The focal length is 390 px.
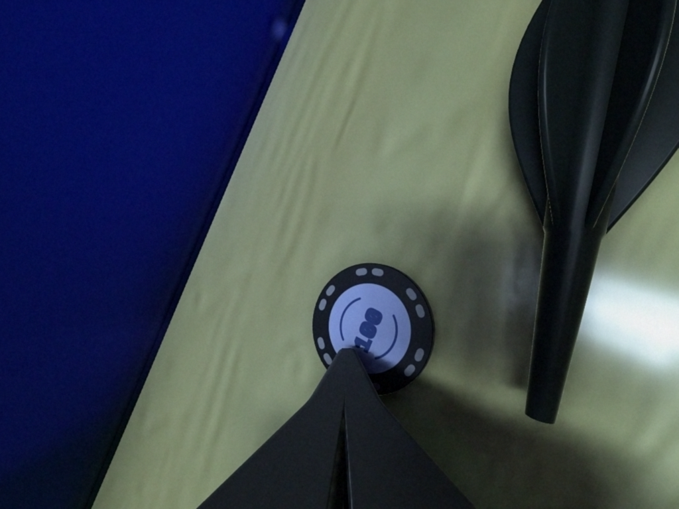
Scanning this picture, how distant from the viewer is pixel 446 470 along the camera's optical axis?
0.350ft

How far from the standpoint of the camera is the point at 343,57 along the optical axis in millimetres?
136

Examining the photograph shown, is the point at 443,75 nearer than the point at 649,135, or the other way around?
the point at 649,135

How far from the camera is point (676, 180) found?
0.090 metres

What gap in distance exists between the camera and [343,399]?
8.0 cm

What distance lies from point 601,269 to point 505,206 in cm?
2.8

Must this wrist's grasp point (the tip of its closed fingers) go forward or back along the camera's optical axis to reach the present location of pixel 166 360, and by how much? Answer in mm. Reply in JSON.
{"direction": "forward", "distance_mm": 45}

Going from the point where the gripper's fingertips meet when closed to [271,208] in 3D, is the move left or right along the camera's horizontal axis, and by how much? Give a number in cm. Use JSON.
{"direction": "left", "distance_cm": 2.8}

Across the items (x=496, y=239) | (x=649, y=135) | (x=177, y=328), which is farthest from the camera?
(x=177, y=328)

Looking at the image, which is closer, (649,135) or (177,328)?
(649,135)

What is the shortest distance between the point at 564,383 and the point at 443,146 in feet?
0.236

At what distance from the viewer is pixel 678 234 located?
89 mm

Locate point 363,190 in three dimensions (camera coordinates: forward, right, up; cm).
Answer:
(12.7, 0.8, 2.1)

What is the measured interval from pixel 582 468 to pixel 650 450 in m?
0.015

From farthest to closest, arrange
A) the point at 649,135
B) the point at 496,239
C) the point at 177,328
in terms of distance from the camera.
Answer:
the point at 177,328
the point at 496,239
the point at 649,135

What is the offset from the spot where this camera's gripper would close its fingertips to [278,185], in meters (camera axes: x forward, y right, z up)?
(0.027, -0.025, 0.059)

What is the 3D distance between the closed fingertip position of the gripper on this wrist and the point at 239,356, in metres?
0.049

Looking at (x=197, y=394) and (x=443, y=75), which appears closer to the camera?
(x=443, y=75)

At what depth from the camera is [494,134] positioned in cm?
11.0

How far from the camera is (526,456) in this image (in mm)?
98

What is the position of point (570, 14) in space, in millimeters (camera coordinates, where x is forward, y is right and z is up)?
(72, 43, 45)

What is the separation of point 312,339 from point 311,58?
10.2 cm

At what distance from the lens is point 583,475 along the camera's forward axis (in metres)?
0.093

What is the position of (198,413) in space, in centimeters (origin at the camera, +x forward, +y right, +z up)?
(15.0, -5.5, -6.2)

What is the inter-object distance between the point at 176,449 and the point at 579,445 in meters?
0.141

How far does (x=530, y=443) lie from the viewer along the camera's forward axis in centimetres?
9.8
